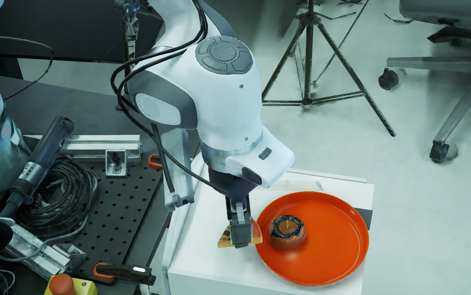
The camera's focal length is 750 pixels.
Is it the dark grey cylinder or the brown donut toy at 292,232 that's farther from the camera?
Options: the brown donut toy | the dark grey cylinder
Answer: the dark grey cylinder
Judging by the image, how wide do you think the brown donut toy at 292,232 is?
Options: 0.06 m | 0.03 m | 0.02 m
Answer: 0.06 m
